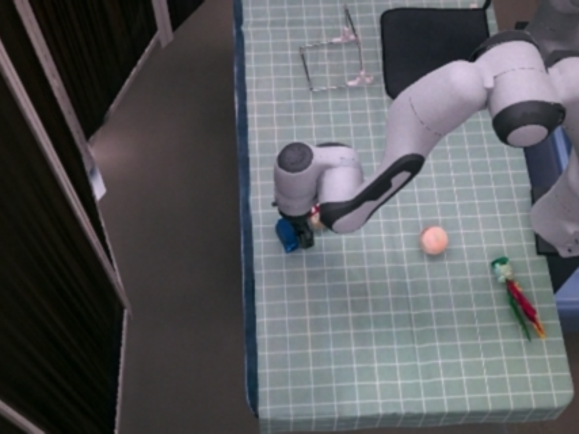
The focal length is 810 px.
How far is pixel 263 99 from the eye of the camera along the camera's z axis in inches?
81.68

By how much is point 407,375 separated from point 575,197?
522 millimetres

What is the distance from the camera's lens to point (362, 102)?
2.074 metres

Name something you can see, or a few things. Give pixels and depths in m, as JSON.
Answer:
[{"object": "colourful toy", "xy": [499, 265], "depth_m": 1.847}, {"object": "pale pink ball", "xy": [431, 239], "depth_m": 1.841}]

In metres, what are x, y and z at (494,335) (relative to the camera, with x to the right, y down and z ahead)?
(0.456, 0.264, 1.806)

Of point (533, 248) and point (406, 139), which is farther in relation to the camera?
point (533, 248)

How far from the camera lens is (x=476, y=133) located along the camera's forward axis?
2036 mm

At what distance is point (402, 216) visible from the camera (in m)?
1.932

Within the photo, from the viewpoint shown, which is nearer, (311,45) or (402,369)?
(402,369)

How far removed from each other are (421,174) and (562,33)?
0.489 meters

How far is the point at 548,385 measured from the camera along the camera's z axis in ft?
5.767

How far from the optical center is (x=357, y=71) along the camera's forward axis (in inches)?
83.31

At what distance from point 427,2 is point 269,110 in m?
0.558

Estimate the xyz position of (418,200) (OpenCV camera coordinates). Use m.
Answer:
(0.311, -0.041, 1.952)

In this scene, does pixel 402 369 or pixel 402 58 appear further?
pixel 402 58

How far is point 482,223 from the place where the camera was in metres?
1.927

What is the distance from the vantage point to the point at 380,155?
78.96 inches

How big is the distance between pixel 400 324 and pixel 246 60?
811 mm
